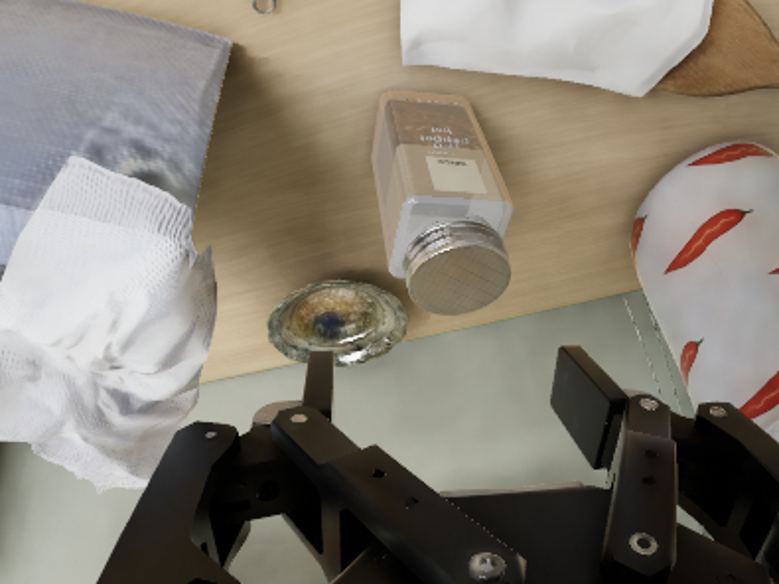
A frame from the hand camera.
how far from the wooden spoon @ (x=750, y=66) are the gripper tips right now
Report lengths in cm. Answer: I estimate 24.3 cm.
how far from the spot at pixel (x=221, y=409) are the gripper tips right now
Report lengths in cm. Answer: I estimate 29.9 cm.
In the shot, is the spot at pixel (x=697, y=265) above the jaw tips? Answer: Yes.
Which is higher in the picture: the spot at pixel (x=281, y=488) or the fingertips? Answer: In the picture, the fingertips appear higher than the spot at pixel (x=281, y=488).
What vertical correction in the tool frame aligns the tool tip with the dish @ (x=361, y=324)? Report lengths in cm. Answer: The gripper's vertical error to the dish @ (x=361, y=324), expressed in its own frame, is 6.1 cm down.
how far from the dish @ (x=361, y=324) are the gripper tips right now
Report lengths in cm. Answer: I estimate 20.6 cm.
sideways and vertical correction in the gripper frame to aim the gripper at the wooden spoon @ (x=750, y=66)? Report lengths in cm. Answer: You'd move 18.5 cm to the right and 12.8 cm up.
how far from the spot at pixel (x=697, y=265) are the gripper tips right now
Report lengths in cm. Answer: I estimate 18.2 cm.
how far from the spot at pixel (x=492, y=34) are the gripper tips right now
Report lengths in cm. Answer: I estimate 14.7 cm.
